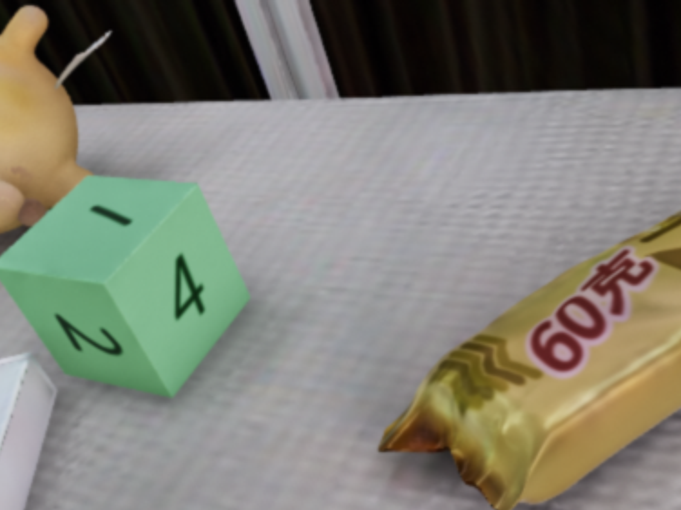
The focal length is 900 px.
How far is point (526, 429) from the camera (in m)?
0.277
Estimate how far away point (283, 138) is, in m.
0.529
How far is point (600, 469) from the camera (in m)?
0.302
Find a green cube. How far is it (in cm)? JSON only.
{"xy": [122, 277], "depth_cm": 34.8}
